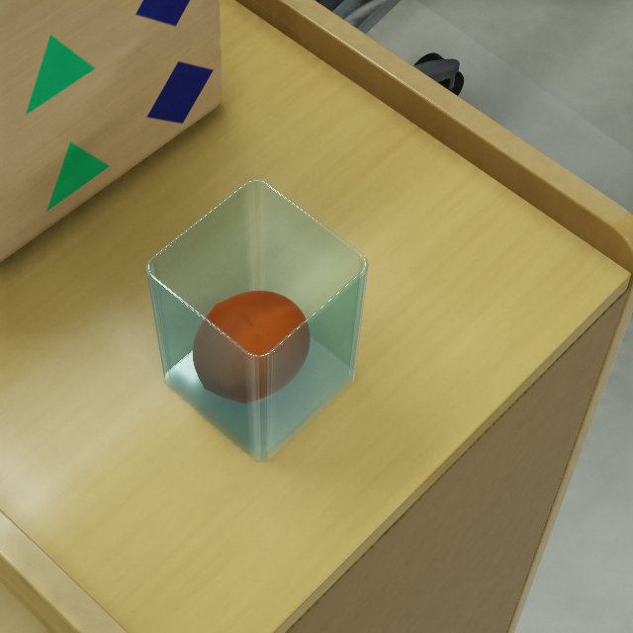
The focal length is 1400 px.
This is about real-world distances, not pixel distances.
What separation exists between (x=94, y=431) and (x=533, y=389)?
17.9 centimetres

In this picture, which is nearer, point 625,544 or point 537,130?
point 625,544

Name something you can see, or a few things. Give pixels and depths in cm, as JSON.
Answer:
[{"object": "glass", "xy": [256, 232], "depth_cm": 54.2}]

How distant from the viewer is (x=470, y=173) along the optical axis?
0.621 metres

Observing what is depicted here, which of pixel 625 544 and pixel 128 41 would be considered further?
pixel 625 544

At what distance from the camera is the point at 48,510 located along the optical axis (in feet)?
1.722

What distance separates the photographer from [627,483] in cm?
166.7

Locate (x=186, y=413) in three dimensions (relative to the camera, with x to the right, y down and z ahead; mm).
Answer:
(-51, 38, 549)

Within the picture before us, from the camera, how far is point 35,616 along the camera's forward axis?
52.4 cm

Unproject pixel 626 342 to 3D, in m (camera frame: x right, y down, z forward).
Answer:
(0.394, 0.033, 1.778)

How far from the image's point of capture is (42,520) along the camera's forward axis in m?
0.522

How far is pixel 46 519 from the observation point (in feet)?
1.715

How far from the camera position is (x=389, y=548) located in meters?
0.551

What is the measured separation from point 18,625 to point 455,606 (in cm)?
28.3

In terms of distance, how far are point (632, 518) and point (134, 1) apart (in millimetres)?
1238

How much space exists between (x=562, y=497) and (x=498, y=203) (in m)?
0.229

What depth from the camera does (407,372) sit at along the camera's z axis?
56.2 centimetres

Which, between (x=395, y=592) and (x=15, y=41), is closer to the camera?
(x=15, y=41)
